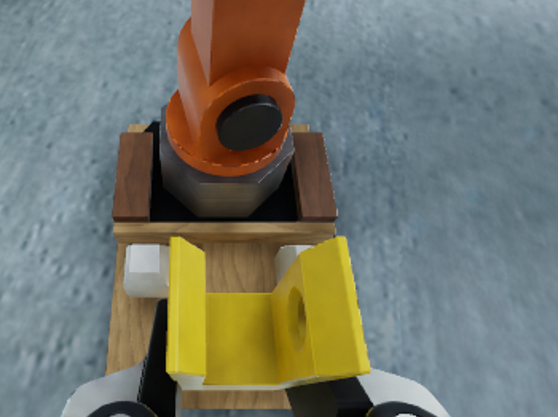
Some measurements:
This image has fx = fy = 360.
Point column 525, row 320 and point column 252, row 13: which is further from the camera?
Point column 525, row 320.
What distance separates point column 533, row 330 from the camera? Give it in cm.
13.8 cm.
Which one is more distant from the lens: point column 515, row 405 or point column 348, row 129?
Point column 348, row 129.
